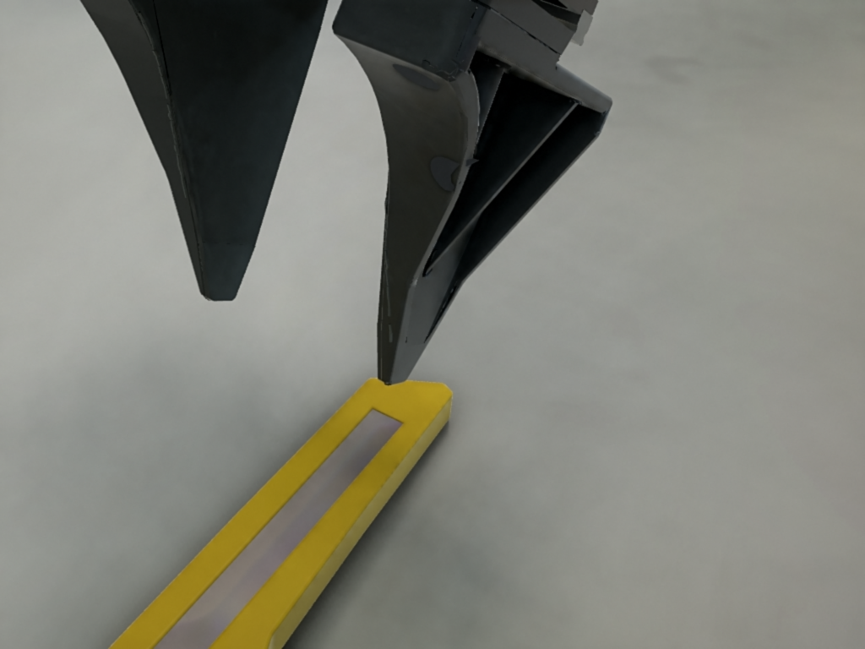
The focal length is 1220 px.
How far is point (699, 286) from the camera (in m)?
0.387
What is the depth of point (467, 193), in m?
0.256
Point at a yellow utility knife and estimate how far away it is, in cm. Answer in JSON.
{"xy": [363, 439], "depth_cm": 31.9}
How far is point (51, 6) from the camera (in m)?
0.489
